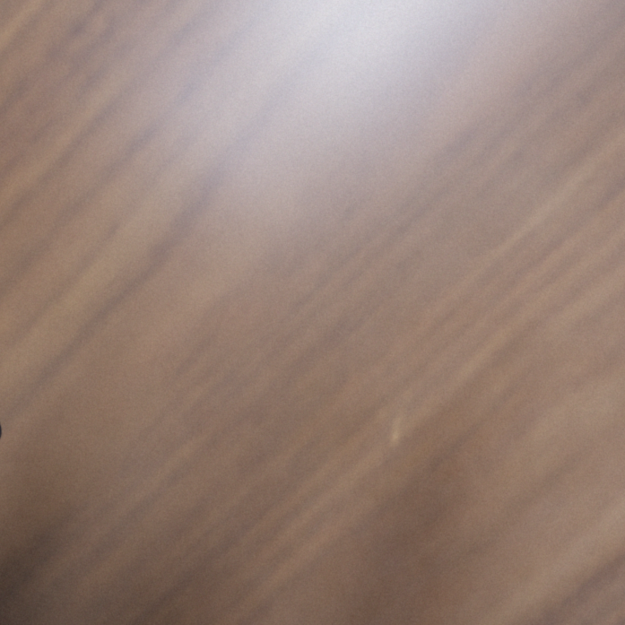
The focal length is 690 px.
Input: Give the depth of the point at (202, 244) relative to the camera.
Output: 14 centimeters
Input: How far away does the point at (445, 116) sit from the point where this was shot?
Output: 14 centimeters
Input: Find the distance between the point at (458, 447) and the point at (202, 244).
Output: 7 centimeters
Input: camera to the point at (458, 447) distance pls
Output: 15 centimeters
Input: what is distance of the point at (182, 157) to the camera
Output: 14 centimeters
Input: Please tell me the depth of the point at (186, 437) as seen from the camera.
Output: 14 centimeters
